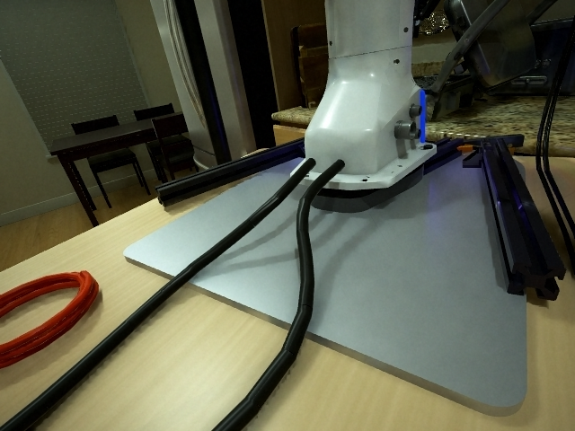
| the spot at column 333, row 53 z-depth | 40.3 centimeters |
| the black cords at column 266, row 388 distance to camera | 18.7 centimeters |
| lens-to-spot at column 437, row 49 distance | 130.9 centimeters |
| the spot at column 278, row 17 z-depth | 125.4 centimeters |
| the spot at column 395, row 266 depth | 27.6 centimeters |
